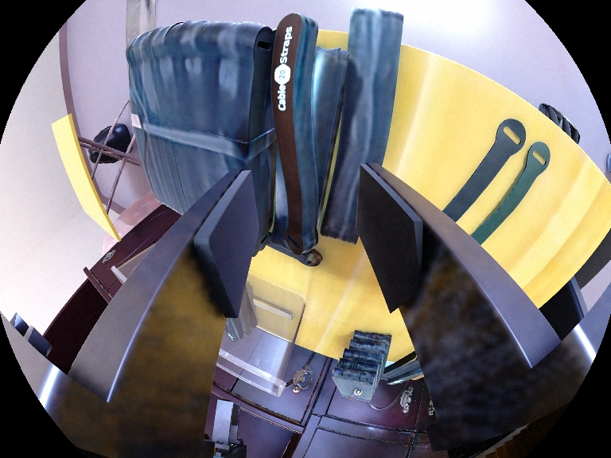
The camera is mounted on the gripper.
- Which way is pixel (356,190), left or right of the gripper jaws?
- right
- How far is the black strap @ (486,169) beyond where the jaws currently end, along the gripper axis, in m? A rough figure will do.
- approximately 0.06 metres
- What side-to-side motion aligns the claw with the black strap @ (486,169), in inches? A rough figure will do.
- right 6 inches
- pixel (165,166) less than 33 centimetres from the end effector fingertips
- yes
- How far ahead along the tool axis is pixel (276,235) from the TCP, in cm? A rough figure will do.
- approximately 13 centimetres
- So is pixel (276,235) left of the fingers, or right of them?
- left
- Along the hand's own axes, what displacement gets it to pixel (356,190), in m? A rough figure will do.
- right 0.04 metres, down 0.03 metres and forward 0.09 metres
